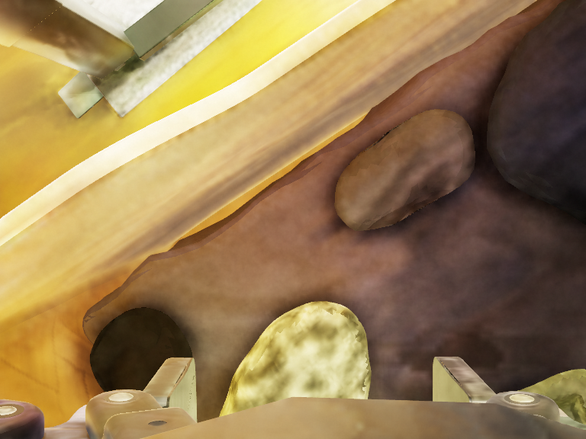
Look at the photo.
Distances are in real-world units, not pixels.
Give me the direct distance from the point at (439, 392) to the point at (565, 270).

10.0 centimeters

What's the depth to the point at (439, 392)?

15.8 centimeters

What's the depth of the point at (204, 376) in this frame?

24.6 centimeters

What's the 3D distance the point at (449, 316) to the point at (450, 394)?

9.7 centimeters

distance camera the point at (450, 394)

14.6 centimeters

